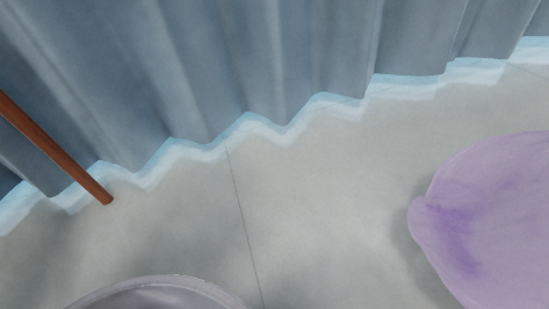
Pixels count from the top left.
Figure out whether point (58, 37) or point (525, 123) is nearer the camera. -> Going with point (58, 37).
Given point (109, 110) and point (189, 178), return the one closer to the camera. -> Point (109, 110) is closest.
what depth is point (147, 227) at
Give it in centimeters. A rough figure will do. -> Around 51 cm.
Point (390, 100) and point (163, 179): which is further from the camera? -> Point (390, 100) is more distant.
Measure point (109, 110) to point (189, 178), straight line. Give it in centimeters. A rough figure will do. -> 22 cm
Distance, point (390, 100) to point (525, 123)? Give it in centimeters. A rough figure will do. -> I'd say 27 cm.
